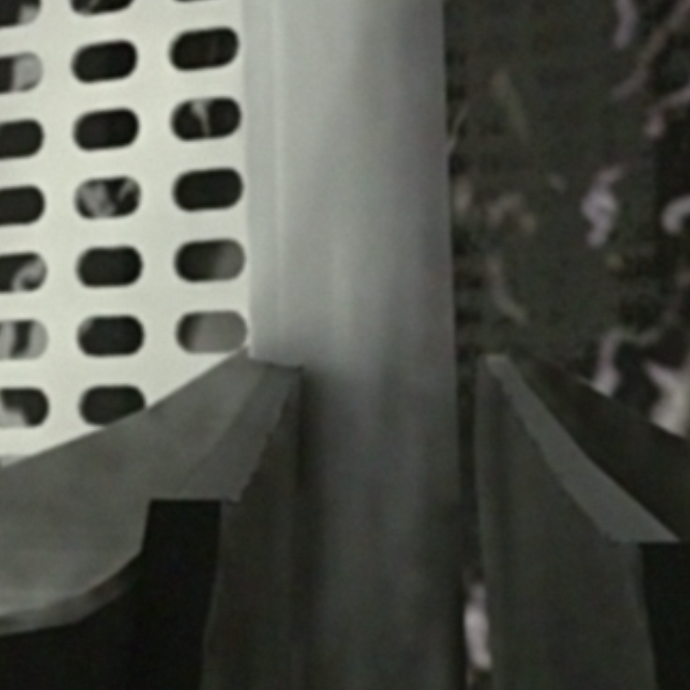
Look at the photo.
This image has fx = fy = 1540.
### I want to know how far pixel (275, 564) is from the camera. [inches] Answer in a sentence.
The range from the camera to pixel (275, 564) is 2.9 inches.

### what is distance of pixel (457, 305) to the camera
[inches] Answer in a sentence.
From the look of it, pixel (457, 305) is 11.3 inches from the camera.

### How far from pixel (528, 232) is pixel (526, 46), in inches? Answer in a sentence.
The direct distance between pixel (526, 46) and pixel (528, 232) works out to 1.3 inches.

